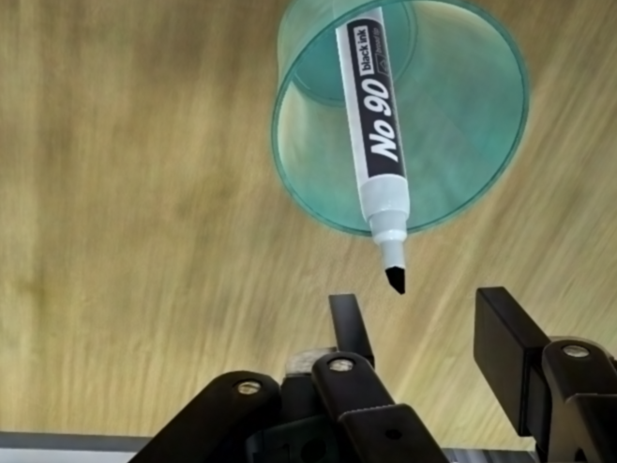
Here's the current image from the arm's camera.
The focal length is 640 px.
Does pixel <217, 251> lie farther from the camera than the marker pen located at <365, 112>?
yep
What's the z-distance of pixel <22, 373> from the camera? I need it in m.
The camera is 0.33 m from pixel <22, 373>.
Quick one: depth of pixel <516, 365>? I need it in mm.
Pixel <516, 365> sits about 139 mm away.
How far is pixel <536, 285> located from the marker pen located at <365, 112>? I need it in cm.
Just about 19 cm.
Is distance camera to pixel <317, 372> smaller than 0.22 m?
yep
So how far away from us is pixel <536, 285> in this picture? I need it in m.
0.35 m.
